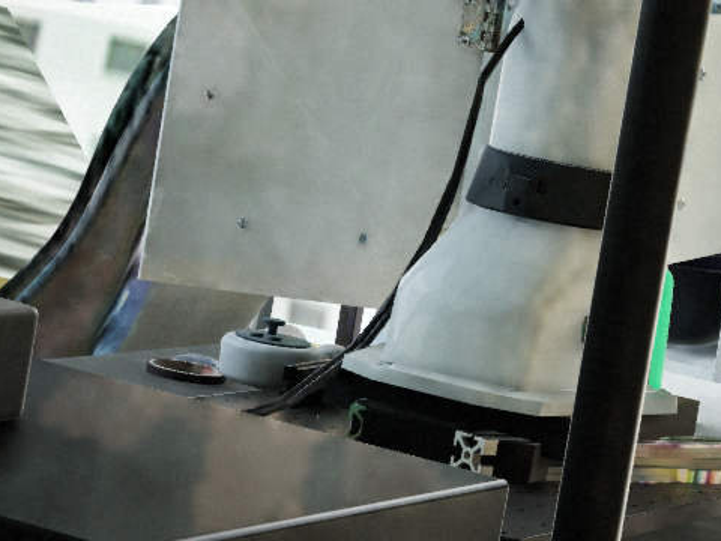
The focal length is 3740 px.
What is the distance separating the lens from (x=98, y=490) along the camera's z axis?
5.063ft

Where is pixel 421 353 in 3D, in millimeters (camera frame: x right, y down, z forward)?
(36, 50, 2223)

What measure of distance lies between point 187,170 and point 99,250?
68.1 centimetres

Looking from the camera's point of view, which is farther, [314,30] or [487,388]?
[314,30]

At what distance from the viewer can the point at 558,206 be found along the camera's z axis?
2.252 meters

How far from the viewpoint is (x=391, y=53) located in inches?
118.30

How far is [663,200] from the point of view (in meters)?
1.765

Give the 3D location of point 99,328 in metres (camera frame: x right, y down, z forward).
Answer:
(-0.262, 0.058, 3.756)

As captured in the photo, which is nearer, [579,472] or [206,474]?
[206,474]

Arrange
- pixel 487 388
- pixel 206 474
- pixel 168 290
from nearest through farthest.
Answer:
pixel 206 474, pixel 487 388, pixel 168 290

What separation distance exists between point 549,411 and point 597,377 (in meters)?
0.414

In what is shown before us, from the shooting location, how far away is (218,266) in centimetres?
300.0

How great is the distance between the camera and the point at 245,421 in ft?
5.832

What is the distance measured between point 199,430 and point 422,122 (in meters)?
1.310

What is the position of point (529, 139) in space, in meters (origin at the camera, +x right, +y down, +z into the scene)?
(0.103, -0.080, 2.272)

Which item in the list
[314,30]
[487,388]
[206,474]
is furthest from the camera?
[314,30]

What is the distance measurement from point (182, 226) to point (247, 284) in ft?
0.236

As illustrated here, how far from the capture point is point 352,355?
224.4 centimetres

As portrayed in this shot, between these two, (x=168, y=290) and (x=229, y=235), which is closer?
(x=229, y=235)

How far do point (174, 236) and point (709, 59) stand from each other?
0.510 m

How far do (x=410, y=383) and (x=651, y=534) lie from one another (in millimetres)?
166

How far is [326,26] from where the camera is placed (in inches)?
117.69

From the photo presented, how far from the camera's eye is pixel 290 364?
7.794 feet
